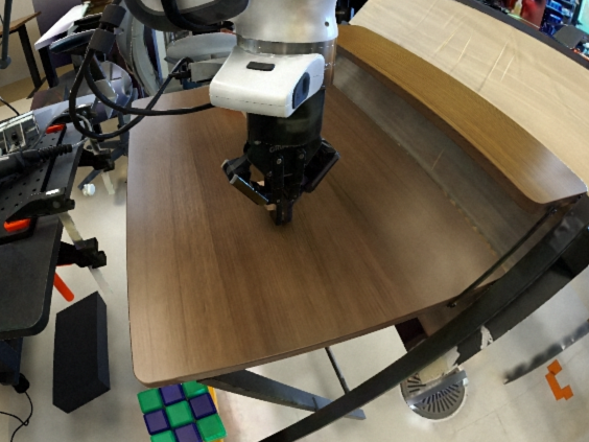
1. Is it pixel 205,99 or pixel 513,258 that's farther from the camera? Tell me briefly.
That would be pixel 205,99.
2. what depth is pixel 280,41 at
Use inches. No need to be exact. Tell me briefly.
10in, roughly.
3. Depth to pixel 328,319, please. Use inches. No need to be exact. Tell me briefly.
Approximately 14in.
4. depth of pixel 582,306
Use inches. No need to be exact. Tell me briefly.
It's about 47in away.
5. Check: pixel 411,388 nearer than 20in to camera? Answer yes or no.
no
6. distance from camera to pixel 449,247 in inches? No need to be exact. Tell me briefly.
About 17in.
